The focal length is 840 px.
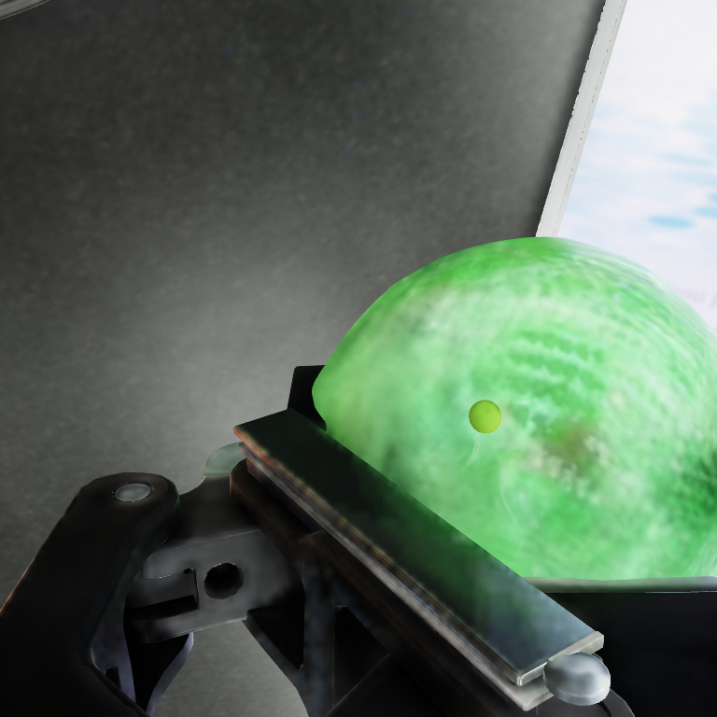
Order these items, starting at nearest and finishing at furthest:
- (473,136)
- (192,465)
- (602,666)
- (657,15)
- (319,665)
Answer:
(602,666) < (319,665) < (657,15) < (473,136) < (192,465)

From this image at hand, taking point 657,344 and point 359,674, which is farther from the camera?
point 657,344

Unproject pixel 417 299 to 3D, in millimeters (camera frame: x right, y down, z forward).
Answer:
(9, -9, 135)

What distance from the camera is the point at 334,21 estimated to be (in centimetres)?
22.4

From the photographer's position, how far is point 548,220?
25.1cm

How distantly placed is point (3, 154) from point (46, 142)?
0.48 inches

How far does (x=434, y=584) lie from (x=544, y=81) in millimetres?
190

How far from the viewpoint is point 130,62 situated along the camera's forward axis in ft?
0.730

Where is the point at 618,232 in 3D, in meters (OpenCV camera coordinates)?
(0.076, -0.037, 0.246)

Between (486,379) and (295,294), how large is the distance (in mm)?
142

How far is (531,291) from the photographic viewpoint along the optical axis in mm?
128

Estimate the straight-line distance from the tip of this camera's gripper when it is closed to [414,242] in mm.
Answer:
93

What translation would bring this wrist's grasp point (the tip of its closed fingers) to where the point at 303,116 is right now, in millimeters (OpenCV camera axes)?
(-44, -74, 61)

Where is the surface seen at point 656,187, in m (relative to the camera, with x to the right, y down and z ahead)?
(0.085, -0.049, 0.241)

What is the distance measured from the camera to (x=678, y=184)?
0.793 ft

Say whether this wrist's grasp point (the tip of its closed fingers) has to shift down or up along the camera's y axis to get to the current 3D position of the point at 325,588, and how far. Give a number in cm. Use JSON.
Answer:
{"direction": "down", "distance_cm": 2.0}

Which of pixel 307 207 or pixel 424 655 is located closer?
pixel 424 655

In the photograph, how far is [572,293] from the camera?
12.7 cm

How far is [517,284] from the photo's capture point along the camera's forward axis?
0.129m

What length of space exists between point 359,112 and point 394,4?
0.029 m

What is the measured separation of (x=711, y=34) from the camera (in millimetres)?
224

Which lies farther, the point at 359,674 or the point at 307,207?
the point at 307,207

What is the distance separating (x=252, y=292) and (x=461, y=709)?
0.190 meters

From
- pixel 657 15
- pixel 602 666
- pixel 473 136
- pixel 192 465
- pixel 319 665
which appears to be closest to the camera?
pixel 602 666

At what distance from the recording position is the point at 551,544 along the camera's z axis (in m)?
0.118

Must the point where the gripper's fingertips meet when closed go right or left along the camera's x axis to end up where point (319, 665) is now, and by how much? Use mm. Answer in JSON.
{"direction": "left", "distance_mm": 34}
